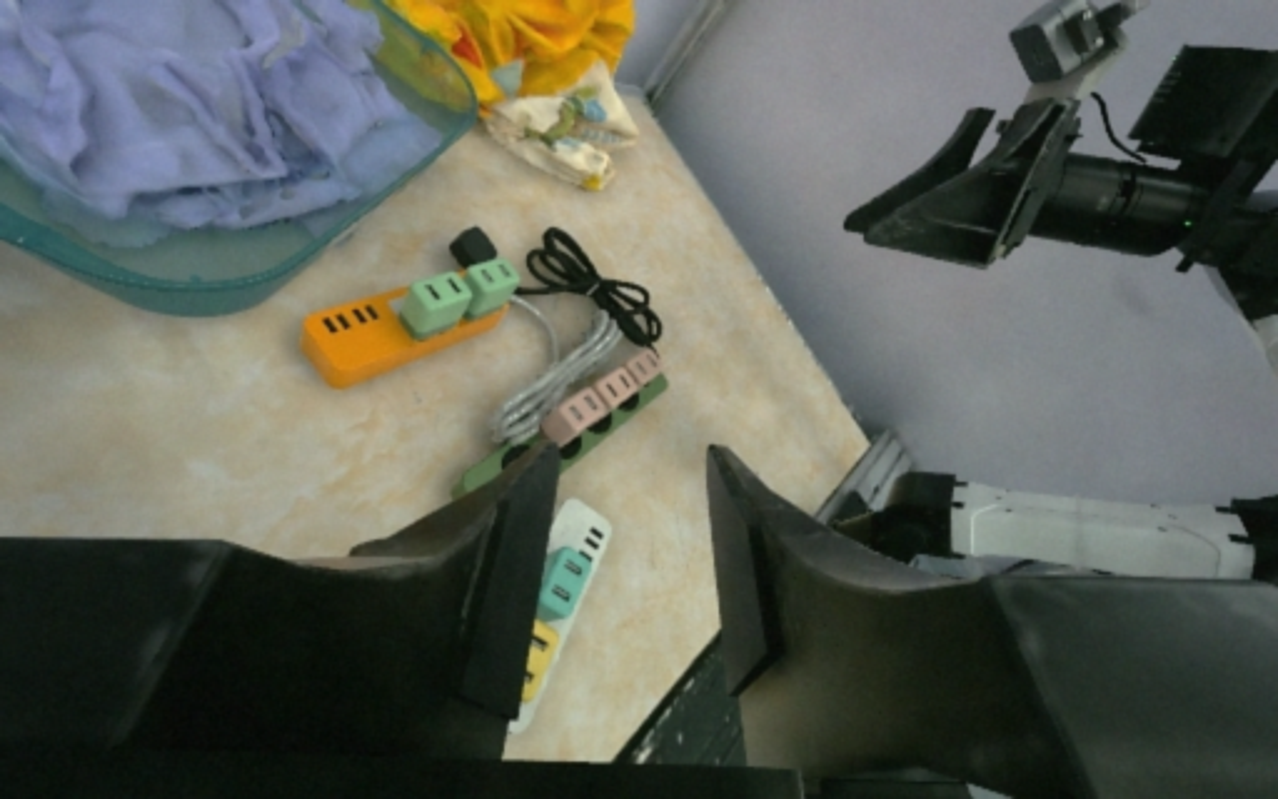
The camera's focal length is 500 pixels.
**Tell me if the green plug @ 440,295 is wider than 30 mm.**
yes

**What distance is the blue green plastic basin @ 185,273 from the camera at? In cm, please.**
approximately 34.3 cm

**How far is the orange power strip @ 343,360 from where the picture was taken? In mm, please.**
approximately 349 mm

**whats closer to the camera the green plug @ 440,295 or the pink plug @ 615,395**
the green plug

